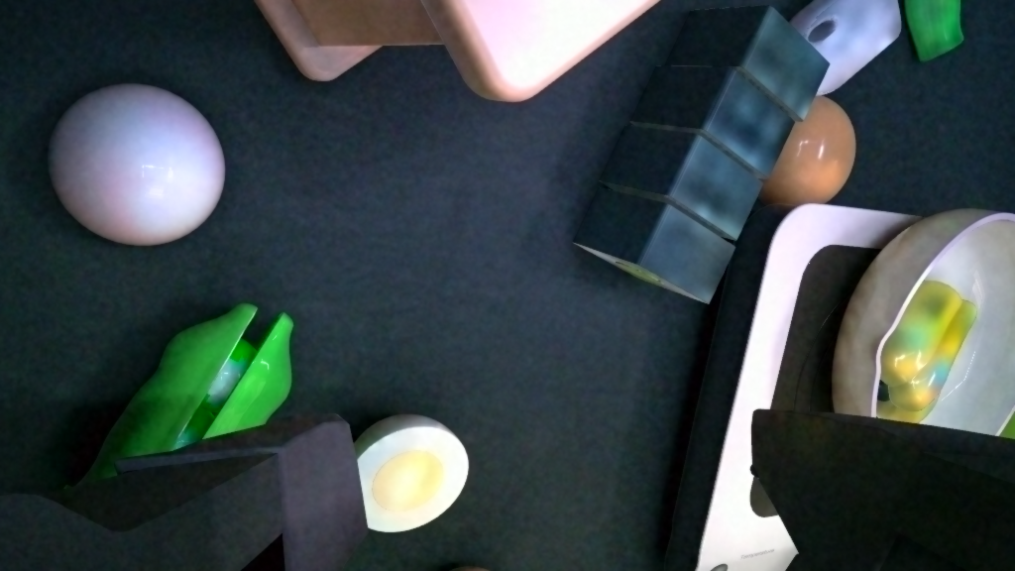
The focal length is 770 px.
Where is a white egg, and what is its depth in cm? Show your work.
Position in the image: (170, 159)
Edge pixels: (136, 83), (136, 245)
Span in the image = 245 − 83 = 162 px
True span ≈ 3.9 cm
Distance from the camera = focal length × true span ÷ span in the image = 770 × 3.9 ÷ 162 = 18.5 cm
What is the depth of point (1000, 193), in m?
0.411
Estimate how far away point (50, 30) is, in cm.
18.0
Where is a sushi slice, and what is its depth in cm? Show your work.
Position in the image: (627, 226)
Edge pixels: (587, 209), (723, 274)
Span in the image = √((723 − 587)² + (274 − 209)²) = 151 px
True span ≈ 5.1 cm
Distance from the camera = focal length × true span ÷ span in the image = 770 × 5.1 ÷ 151 = 26.0 cm
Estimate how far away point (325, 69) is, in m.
0.204
